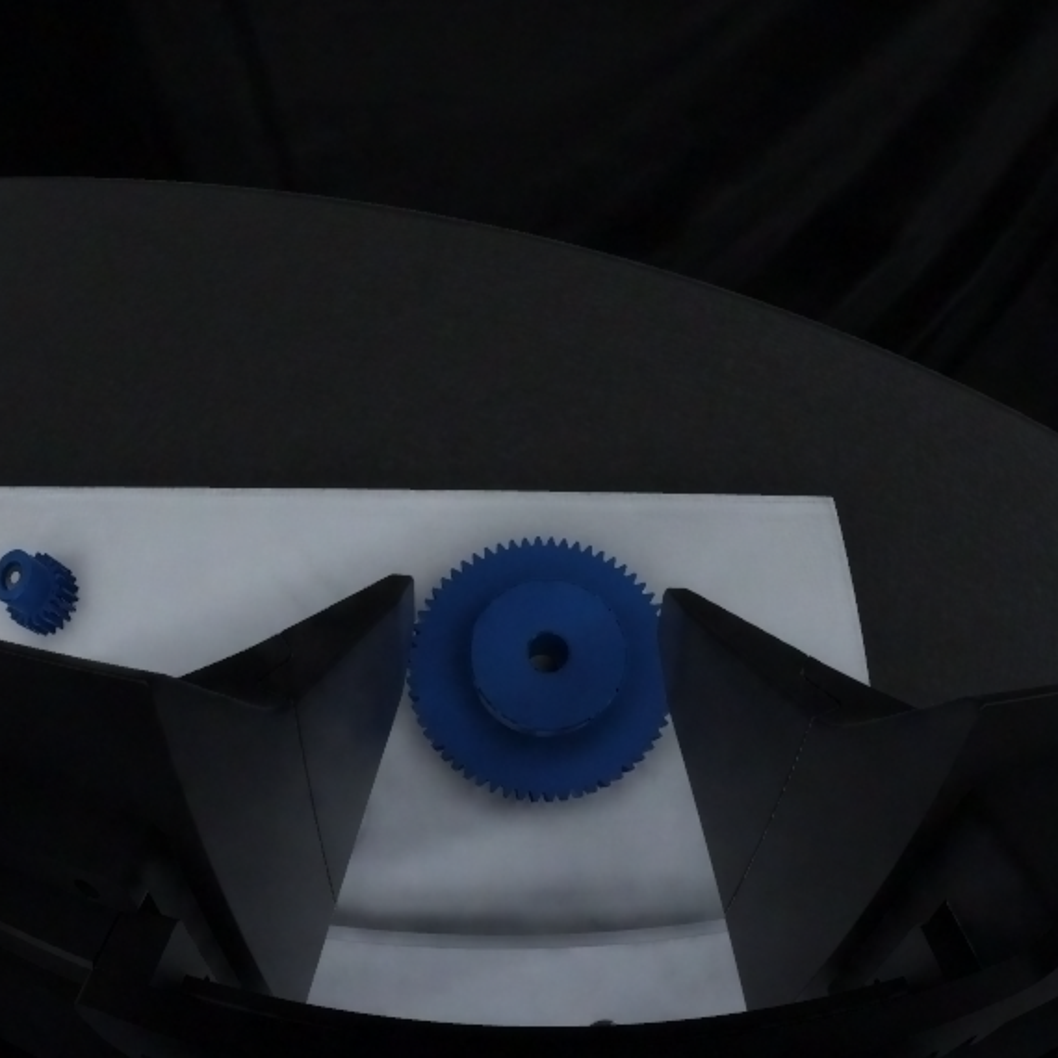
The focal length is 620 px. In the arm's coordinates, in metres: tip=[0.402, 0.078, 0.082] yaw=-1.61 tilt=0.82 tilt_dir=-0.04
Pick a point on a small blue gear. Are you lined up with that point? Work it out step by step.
Small blue gear: at (26, 606)
Where the gripper would land if it went straight down: (531, 637)
Gap right in the picture ≈ -0.134 m
Gap up in the picture ≈ -0.005 m, after correcting for the viewing angle (in raw pixels, the point is above the landing spot)
Picture right, in the arm's axes = (cos(yaw), sin(yaw)) = (cos(-1.61), sin(-1.61)) = (-0.039, -0.999)
Picture up, in the arm's axes = (-sin(yaw), cos(yaw)) = (0.999, -0.039)
Move = gap right · picture right + gap up · picture up = -0.134 · (-0.039, -0.999) + (-0.005) · (0.999, -0.039) = (0.000, 0.134) m
Goal = tip + move = (0.402, 0.078) + (0.000, 0.134) = (0.402, 0.212) m
Length of the move = √(0.000² + 0.134²) = 0.134 m
Lined up (within 0.02 m)? 0.134 ≥ 0.02, so no
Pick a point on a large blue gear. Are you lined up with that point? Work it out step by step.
Large blue gear: at (450, 672)
Where the gripper would land if it went straight down: (531, 637)
Gap right in the picture ≈ -0.018 m
Gap up in the picture ≈ -0.007 m
Picture right, in the arm's axes = (cos(yaw), sin(yaw)) = (cos(-1.61), sin(-1.61)) = (-0.039, -0.999)
Picture up, in the arm's axes = (-sin(yaw), cos(yaw)) = (0.999, -0.039)
Move = gap right · picture right + gap up · picture up = -0.018 · (-0.039, -0.999) + (-0.007) · (0.999, -0.039) = (-0.006, 0.018) m
Goal = tip + move = (0.402, 0.078) + (-0.006, 0.018) = (0.396, 0.096) m
Length of the move = √((-0.006)² + 0.018²) = 0.019 m
Lined up (within 0.02 m)? 0.019 < 0.02, so yes
